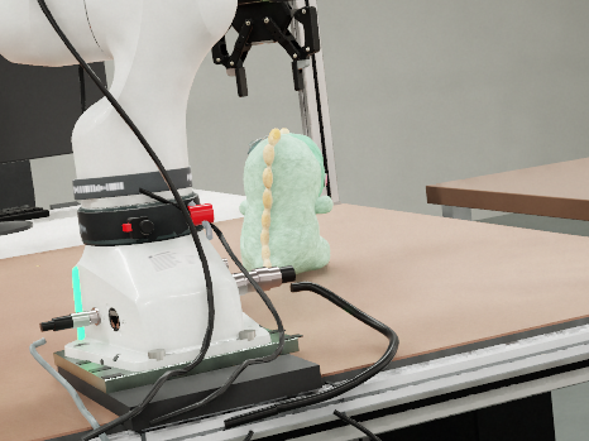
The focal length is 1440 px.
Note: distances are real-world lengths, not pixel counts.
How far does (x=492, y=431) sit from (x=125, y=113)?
4.117 feet

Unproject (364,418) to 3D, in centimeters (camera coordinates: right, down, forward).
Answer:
(6.6, 18.7, 135.6)

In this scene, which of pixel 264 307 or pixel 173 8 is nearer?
pixel 173 8

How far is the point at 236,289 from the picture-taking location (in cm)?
136.1

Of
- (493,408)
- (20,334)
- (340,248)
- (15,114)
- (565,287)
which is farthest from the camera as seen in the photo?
(15,114)

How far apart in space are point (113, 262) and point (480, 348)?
0.366 m

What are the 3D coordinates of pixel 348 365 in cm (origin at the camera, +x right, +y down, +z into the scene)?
(5.0, 13.6, 134.7)

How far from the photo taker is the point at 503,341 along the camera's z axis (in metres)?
1.416

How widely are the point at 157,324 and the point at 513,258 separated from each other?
64.6 centimetres

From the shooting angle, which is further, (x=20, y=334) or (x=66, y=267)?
(x=66, y=267)

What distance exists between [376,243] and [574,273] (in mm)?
468

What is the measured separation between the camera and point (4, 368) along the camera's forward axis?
5.000 feet

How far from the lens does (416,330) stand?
1466 millimetres

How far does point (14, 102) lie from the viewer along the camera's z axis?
113.94 inches

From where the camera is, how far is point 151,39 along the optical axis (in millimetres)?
1351

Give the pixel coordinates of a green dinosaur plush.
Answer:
(291, 171)

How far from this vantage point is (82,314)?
4.560 ft

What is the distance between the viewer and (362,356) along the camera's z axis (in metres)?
1.376
